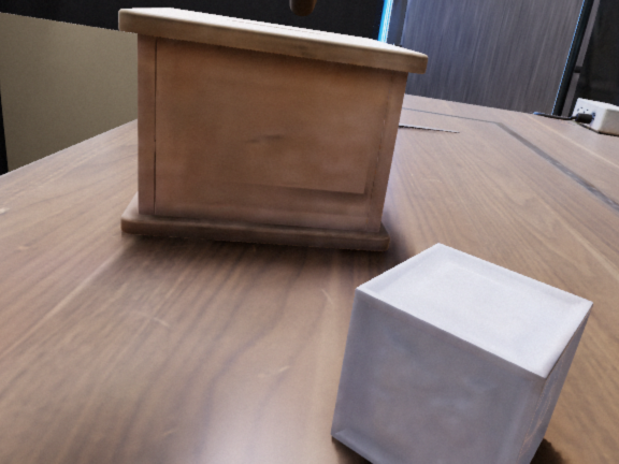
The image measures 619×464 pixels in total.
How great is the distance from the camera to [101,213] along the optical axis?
0.306 metres

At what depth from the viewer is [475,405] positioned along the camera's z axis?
0.129m

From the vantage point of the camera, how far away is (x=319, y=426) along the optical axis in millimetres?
167

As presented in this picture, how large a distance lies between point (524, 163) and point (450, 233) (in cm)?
29.6

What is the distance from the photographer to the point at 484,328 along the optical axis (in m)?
0.134

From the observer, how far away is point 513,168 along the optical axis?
1.820 feet

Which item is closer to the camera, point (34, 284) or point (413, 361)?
point (413, 361)

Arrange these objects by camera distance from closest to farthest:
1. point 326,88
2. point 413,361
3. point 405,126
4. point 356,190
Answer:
point 413,361, point 326,88, point 356,190, point 405,126

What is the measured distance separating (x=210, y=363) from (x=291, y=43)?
0.153 metres

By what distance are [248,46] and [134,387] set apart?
6.30 inches

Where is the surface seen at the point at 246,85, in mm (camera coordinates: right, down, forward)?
(-31, -74, 265)

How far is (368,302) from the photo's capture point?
143 millimetres

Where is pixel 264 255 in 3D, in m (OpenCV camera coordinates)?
(-0.023, 0.012, 0.280)

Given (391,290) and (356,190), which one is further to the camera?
(356,190)

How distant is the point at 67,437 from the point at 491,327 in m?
0.124

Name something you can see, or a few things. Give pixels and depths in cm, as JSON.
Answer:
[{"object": "small white box", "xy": [489, 362], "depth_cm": 12.4}, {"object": "wooden box", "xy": [327, 140], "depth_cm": 28.0}, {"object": "white power strip", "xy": [616, 120], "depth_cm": 89.3}]

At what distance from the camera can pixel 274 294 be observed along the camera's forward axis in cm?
24.2

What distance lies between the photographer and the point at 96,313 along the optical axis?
21.3 centimetres
